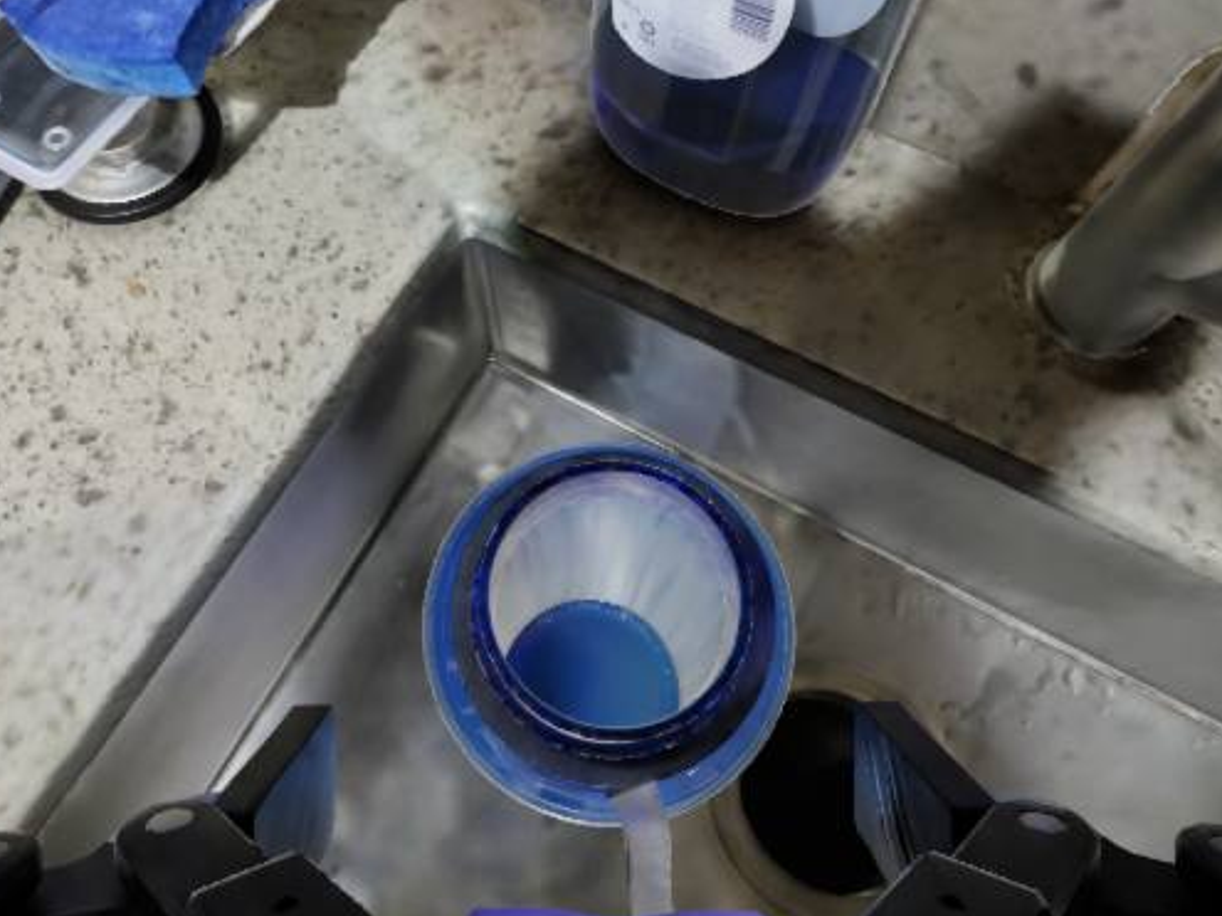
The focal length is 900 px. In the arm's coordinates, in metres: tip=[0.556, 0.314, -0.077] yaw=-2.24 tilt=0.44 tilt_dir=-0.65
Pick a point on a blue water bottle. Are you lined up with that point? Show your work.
Blue water bottle: at (630, 635)
Going straight down, the gripper lands at: (589, 731)
Error right in the image ≈ 0.028 m
Error up in the image ≈ 0.055 m
Image right, in the arm's axes = (cos(yaw), sin(yaw)) = (cos(-2.24), sin(-2.24)) = (-0.620, -0.784)
Image up, in the arm's axes = (-sin(yaw), cos(yaw)) = (0.784, -0.620)
Move = error right × image right + error up × image up = 0.028 × (-0.620, -0.784) + 0.055 × (0.784, -0.620) = (0.026, -0.056) m
New position = tip + move = (0.556, 0.314) + (0.026, -0.056) = (0.582, 0.258) m
Length of the move = √(0.026² + (-0.056)²) = 0.062 m
Lined up (within 0.02 m)? 0.062 ≥ 0.02, so no
